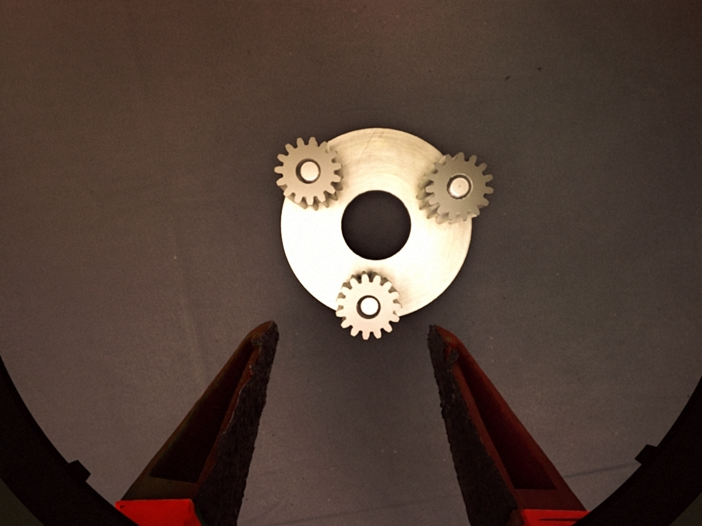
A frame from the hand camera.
The camera sees the steel planetary gear at [457, 209] at a depth of 16.3 centimetres.
In camera coordinates, point [273, 491] has a depth of 21.1 centimetres.
In this photo, of point [335, 181] and point [286, 271], the one closer to the camera is point [335, 181].
Point [593, 206] appears at a camera distance of 19.5 centimetres.
The photo places point [582, 8] at a depth of 18.7 centimetres.
The photo places point [31, 389] at a depth of 21.1 centimetres.
